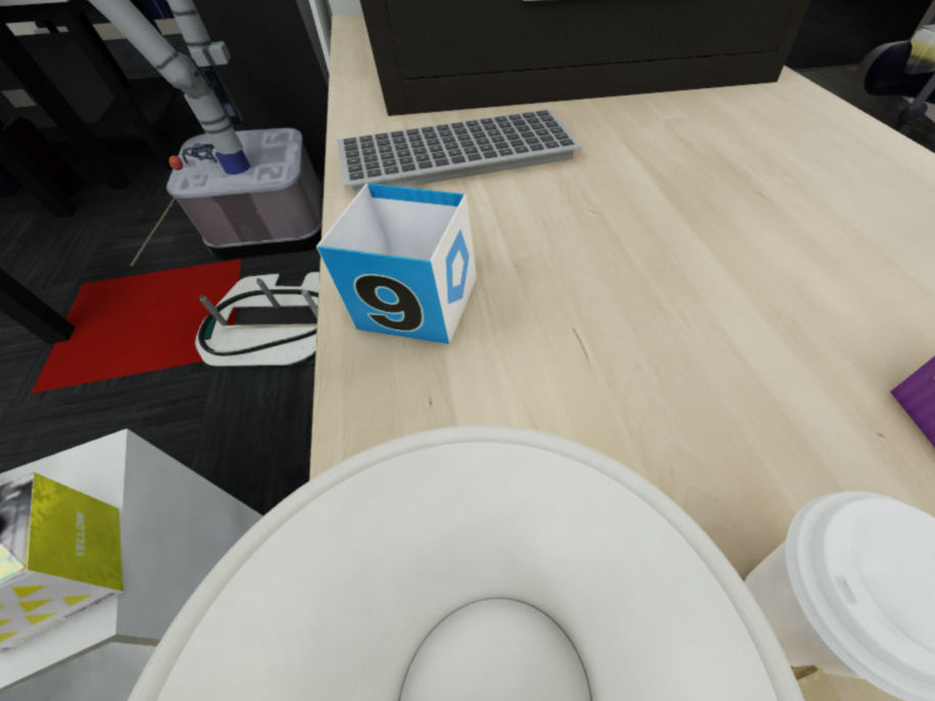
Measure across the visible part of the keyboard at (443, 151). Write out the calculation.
Actual size ≈ 30.0 cm
Edge pixels: (340, 168), (570, 132)
Size in the image = √((570 - 340)² + (168 - 132)²) = 233 px
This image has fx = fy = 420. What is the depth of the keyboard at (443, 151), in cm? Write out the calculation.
Depth = focal length · actual size / size in the image = 420 · 30.0 / 233 = 54.1 cm
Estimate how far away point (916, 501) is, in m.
0.29
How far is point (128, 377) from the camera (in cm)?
143.5
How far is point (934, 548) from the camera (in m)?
0.18
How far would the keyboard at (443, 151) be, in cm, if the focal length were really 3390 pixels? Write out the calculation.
Depth = focal length · actual size / size in the image = 3390 · 30.0 / 233 = 436.5 cm
